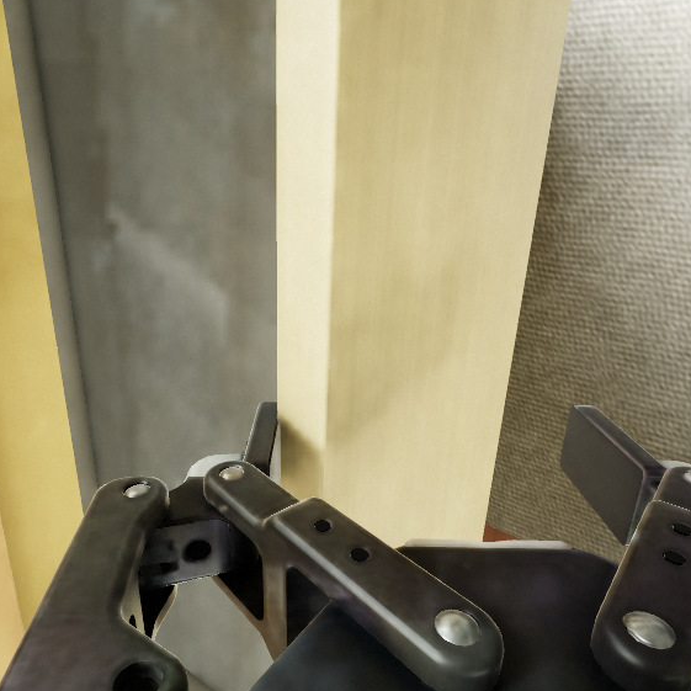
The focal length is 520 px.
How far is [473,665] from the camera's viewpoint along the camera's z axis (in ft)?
0.205

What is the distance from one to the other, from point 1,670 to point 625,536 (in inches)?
10.27

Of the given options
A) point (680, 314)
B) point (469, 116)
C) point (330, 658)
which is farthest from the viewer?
point (680, 314)

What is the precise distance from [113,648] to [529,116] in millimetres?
246

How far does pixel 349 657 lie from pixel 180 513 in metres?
0.049

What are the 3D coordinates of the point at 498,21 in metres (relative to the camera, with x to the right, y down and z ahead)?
(0.051, -0.109, 0.179)

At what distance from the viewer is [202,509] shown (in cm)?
10.5

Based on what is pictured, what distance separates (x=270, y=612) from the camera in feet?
0.309

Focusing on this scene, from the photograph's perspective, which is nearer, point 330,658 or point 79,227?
point 330,658

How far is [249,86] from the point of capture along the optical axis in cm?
32.2

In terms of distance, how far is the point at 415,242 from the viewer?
0.159 meters

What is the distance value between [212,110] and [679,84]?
0.383 meters

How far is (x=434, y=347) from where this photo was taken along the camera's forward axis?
0.631 feet

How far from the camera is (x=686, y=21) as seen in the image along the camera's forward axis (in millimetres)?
432

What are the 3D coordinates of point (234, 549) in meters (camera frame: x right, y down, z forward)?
(-0.024, 0.044, 0.108)

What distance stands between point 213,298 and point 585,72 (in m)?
0.388

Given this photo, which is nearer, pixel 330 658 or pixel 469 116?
pixel 330 658

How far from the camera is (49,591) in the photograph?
0.075 m

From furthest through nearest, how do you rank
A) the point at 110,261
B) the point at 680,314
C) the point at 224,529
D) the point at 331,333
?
the point at 680,314, the point at 110,261, the point at 331,333, the point at 224,529

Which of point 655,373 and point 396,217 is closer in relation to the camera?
point 396,217

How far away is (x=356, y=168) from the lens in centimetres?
12.2

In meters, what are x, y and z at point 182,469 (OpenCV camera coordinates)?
(-0.149, 0.114, 0.463)
